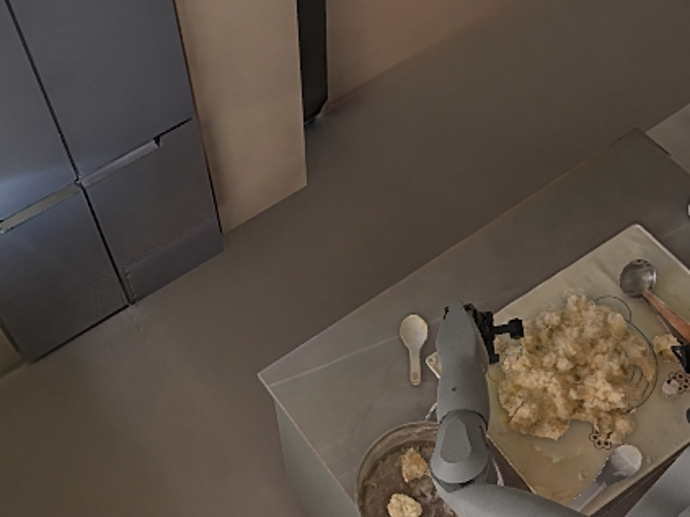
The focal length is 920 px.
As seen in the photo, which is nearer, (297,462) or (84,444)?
(297,462)

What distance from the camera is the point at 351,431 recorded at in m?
2.17

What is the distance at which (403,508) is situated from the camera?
2046 millimetres

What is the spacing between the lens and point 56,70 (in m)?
2.36

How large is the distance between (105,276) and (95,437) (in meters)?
0.56

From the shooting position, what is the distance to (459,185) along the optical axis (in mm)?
3709

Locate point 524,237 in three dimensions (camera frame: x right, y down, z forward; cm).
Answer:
(46.8, -5.6, 245.1)

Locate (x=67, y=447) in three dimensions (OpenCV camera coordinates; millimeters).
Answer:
(-957, 653, 3127)

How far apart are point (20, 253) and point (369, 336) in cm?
119.6

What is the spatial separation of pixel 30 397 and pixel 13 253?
68.7 cm

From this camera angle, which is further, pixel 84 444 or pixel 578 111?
pixel 578 111

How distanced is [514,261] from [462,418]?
73.0 centimetres

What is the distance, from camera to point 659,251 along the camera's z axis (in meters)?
2.43

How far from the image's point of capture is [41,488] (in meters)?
3.05

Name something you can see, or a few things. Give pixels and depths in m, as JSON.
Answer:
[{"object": "silver metal pot", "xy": [371, 486], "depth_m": 2.096}, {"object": "silver metal spoon", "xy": [619, 463], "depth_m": 2.127}]

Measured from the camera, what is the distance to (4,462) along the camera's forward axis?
3098 millimetres

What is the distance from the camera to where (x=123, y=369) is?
3.28m

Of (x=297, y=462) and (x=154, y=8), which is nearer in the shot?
(x=154, y=8)
